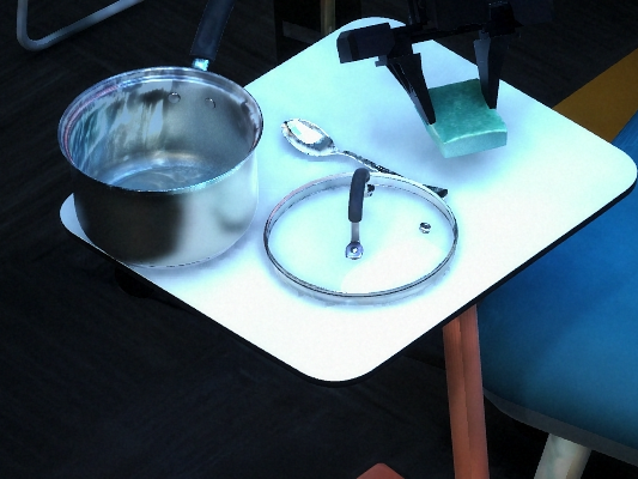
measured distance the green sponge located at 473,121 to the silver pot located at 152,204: 0.31 m
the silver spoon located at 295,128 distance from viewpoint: 2.65 m
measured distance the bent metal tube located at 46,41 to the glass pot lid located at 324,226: 1.38 m
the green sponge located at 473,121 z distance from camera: 2.58 m
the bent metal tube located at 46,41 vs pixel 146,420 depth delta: 0.54 m
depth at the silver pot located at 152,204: 2.47 m
